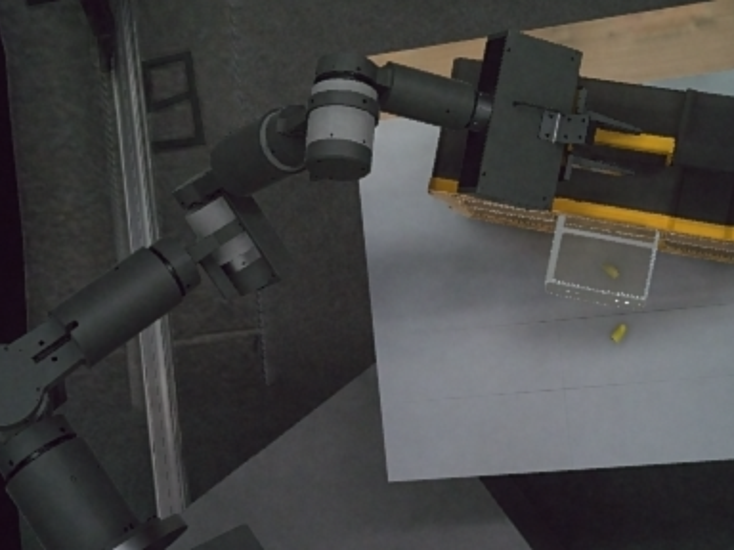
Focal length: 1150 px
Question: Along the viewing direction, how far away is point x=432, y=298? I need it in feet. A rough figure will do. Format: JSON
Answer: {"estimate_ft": 5}

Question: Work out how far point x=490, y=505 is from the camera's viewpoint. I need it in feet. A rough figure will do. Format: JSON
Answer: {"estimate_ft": 6}

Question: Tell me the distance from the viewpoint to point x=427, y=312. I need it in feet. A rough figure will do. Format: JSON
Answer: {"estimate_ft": 5}

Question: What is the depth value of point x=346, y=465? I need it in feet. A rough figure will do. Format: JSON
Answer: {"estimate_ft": 6}

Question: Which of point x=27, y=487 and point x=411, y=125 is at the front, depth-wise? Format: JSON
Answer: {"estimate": "point x=27, y=487"}

